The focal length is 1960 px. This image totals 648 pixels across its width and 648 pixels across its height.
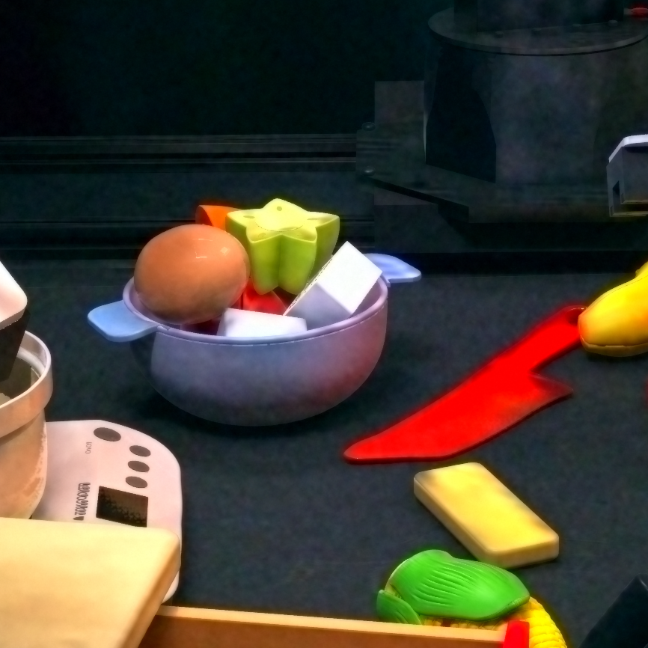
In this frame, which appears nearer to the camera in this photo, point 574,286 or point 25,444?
point 25,444

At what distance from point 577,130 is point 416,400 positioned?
0.722 feet

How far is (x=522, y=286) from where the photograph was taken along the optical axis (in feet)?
3.420

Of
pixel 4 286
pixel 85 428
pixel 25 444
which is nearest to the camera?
pixel 4 286

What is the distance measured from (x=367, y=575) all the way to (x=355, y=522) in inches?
1.77

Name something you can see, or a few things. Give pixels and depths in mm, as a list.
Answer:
- yellow banana (637, 301): 929 mm
- toy corn cob (442, 572): 656 mm
- brown toy egg (177, 262): 838 mm
- round container (218, 384): 841 mm

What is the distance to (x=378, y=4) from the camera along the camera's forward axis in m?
1.290

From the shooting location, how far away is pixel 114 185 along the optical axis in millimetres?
1233

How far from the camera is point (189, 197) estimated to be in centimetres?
120.6

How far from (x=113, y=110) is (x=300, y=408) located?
0.499m

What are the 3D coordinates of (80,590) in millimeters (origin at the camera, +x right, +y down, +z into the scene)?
(-64, 69, 510)

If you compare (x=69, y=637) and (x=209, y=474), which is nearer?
(x=69, y=637)

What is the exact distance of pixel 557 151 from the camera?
3.445 feet

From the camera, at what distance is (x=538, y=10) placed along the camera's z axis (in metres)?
1.066

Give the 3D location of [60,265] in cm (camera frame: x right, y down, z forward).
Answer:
(-14.8, -3.3, 109.4)

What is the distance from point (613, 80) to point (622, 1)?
59 millimetres

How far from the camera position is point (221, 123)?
1.308 m

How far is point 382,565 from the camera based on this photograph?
75.4 centimetres
